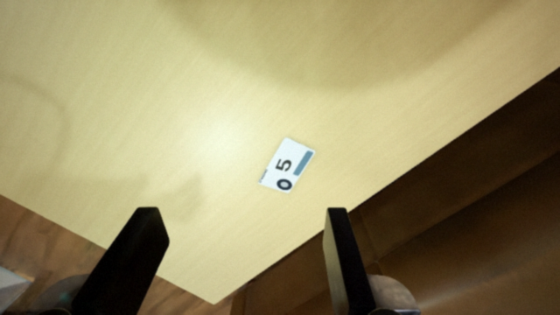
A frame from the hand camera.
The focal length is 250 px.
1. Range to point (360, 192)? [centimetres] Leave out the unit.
37.5
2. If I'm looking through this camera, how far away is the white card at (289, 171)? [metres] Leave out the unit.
0.356
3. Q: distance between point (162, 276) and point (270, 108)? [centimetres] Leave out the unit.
39.6
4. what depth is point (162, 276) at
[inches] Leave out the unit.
18.7
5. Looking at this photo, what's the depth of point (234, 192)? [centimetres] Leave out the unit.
37.7
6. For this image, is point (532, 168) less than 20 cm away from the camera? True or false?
false
